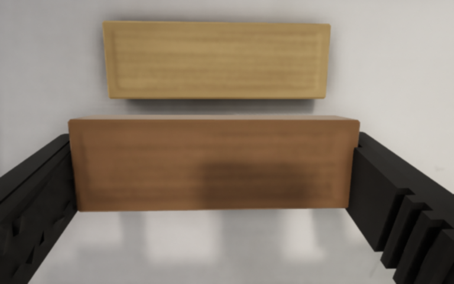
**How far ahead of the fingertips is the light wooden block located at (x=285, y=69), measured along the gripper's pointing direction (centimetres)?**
Roughly 1.8 centimetres ahead of the tips.

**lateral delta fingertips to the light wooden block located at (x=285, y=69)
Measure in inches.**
0.8 inches to the right to line up with the light wooden block located at (x=285, y=69).

